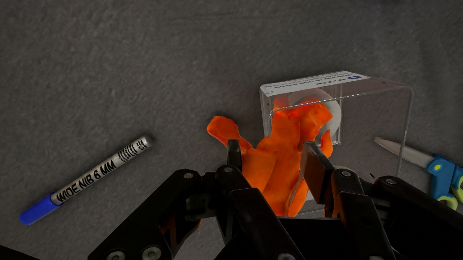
**Project the fingertip-to-marker seen at (73, 188) vector onto the approach axis: how long is it? Reply in plain English.**
About 6.8cm along the axis.

**Which way is the marker seen at (73, 188), left or right of the gripper jaws? Reply in plain English.**
Left, judging by the image.

**Before grasping the spot at pixel (42, 67), does the gripper need to go left? True or false?**
true

**tcp to the spot at pixel (42, 67) along the approach axis, how far
Reply in plain English.**
The spot at pixel (42, 67) is 7.0cm ahead.

**In your own frame, how far and which ways do you need to move to touch the spot at pixel (386, 30)? Reply in plain English.**
Head 11.3cm right, 7.5cm up and 9.1cm forward.

**How far forward until the jaws are level with the spot at pixel (398, 21)? Reply in plain English.**
8.9cm more.

